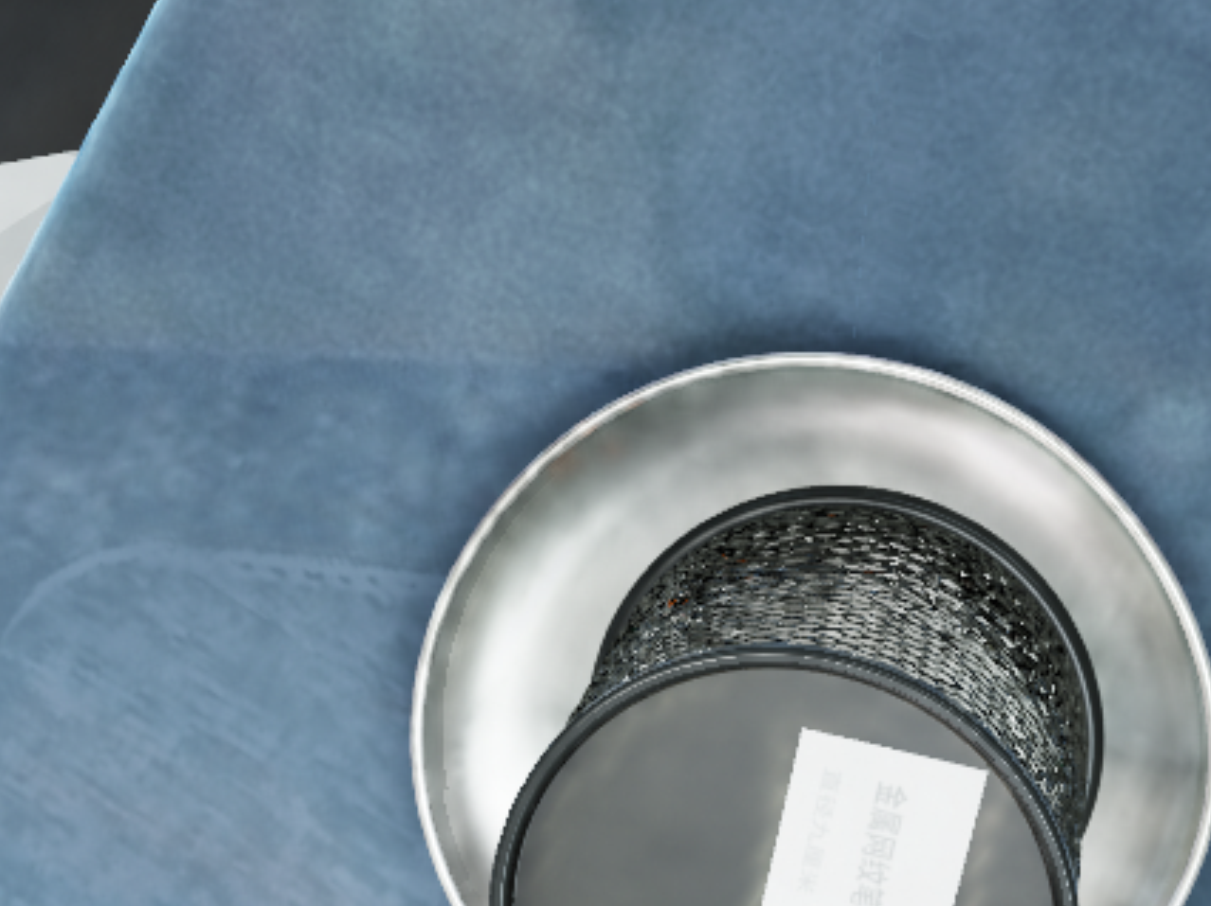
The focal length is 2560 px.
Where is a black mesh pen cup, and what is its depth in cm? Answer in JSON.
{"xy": [672, 879], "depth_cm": 35.6}
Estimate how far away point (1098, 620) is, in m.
0.429
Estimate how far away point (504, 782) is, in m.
0.459
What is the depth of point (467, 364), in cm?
44.2
